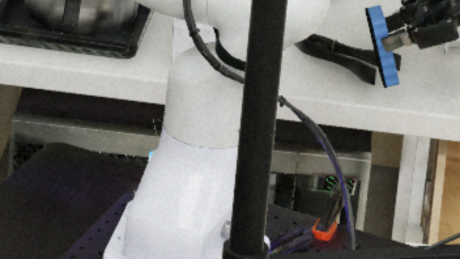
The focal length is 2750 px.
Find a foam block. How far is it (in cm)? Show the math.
Pixel: (390, 76)
Edges: (373, 6), (391, 86)
Apparent span = √((391 − 373)² + (86 − 6)²) = 82 px
Actual span ≈ 11.3 cm
Depth = focal length × actual span ÷ apparent span = 2750 × 11.3 ÷ 82 = 379.0 cm
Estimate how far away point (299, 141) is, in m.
3.916
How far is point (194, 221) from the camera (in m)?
3.237
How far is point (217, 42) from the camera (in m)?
3.216
